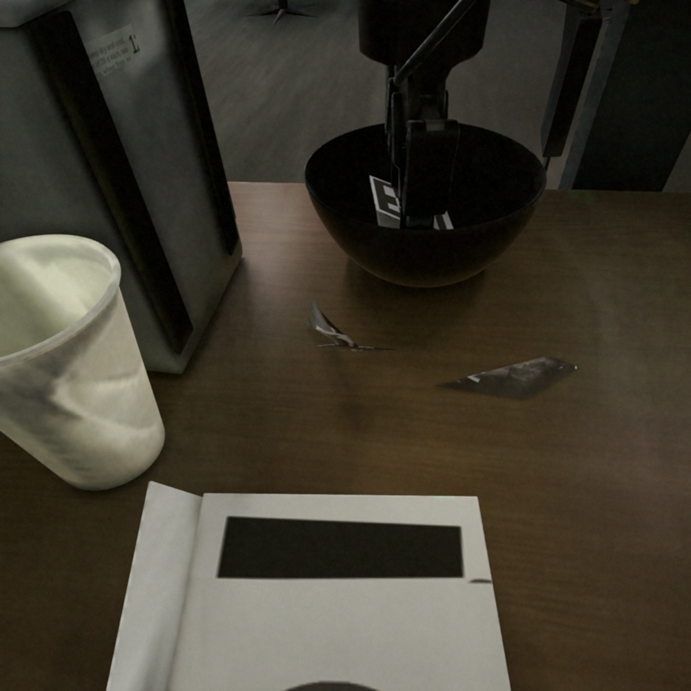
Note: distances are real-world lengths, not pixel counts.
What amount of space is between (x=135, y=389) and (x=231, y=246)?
6.23 inches

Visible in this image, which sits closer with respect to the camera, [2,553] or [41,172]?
[41,172]

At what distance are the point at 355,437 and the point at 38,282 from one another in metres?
0.184

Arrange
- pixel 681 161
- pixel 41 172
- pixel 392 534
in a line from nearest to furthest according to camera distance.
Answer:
1. pixel 392 534
2. pixel 41 172
3. pixel 681 161

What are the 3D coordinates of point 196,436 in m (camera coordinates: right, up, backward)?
(-0.087, -0.053, -0.287)

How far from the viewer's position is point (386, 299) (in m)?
0.361

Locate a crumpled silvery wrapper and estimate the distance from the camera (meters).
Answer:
(341,341), 0.302 meters

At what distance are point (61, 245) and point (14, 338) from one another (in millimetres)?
59

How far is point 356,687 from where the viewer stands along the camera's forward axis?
15.3 cm

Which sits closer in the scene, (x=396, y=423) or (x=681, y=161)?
(x=396, y=423)

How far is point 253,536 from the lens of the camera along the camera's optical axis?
0.610 ft

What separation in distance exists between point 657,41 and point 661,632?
1.650 feet

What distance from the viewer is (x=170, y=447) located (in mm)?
282

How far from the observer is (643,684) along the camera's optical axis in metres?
0.198

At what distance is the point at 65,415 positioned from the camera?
0.211 m

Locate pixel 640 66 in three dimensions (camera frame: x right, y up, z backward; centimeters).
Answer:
(28.7, 27.1, -47.5)

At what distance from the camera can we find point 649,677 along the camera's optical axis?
19.9cm

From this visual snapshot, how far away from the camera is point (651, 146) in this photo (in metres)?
0.528
